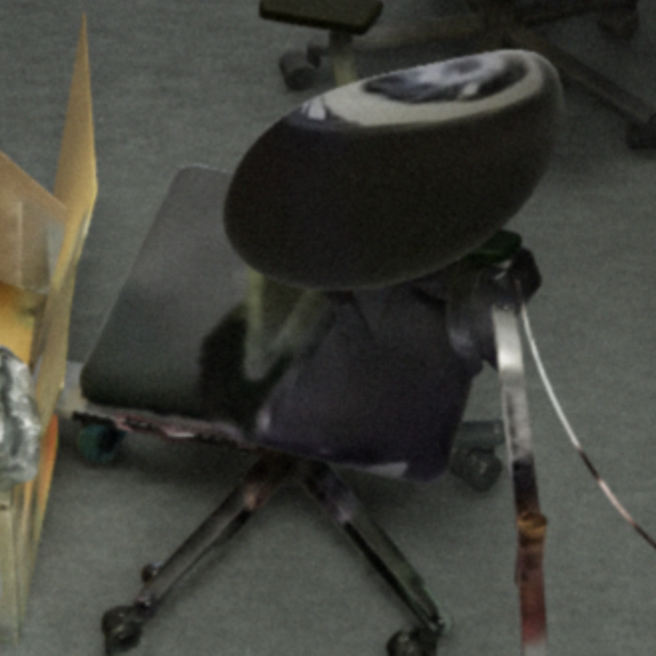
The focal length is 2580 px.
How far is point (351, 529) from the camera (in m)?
3.578
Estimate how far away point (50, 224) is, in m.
3.360
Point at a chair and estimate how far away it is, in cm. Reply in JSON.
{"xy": [353, 208], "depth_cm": 298.6}
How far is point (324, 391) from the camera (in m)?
3.278
